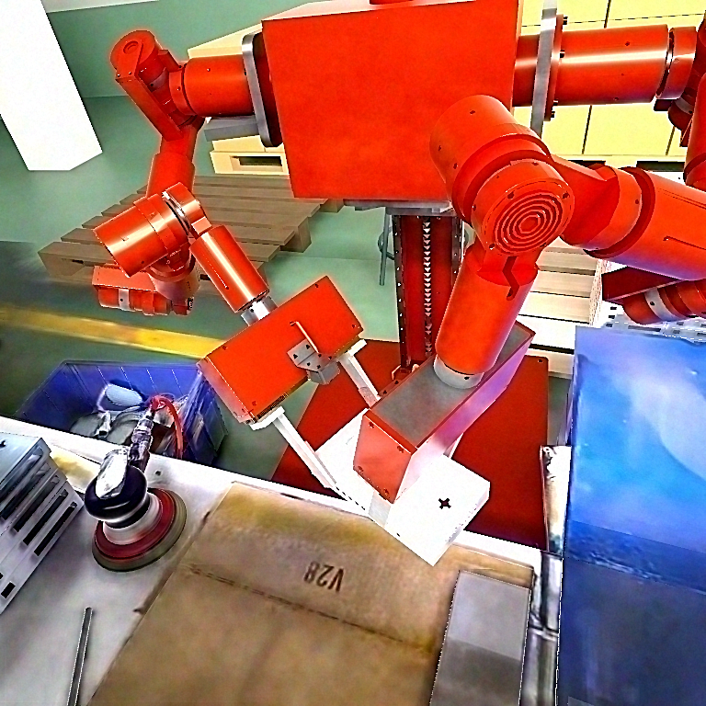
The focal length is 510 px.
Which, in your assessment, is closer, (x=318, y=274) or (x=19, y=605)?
(x=19, y=605)

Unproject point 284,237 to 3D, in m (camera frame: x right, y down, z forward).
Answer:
(-0.310, -0.521, 2.291)

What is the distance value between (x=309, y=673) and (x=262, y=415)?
276 millimetres

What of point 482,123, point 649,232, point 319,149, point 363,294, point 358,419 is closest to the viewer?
point 482,123

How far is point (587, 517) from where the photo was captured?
75.5 cm

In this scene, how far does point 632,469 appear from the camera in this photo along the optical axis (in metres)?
0.81

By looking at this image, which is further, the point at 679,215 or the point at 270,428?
the point at 270,428

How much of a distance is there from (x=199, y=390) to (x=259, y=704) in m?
0.99

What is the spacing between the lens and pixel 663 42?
1.848ft

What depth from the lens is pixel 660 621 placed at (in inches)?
25.02

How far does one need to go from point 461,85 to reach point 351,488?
18.89 inches

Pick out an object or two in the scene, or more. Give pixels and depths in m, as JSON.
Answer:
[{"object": "grey metal block", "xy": [468, 667], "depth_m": 0.481}]

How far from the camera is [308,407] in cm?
126.1

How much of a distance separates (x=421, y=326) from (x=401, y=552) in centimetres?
66.8

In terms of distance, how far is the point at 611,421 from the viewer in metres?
0.89

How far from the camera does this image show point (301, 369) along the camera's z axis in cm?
51.4

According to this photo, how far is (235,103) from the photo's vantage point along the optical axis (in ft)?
2.42

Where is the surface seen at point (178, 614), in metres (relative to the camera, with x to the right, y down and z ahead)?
(-0.202, 0.303, 0.587)
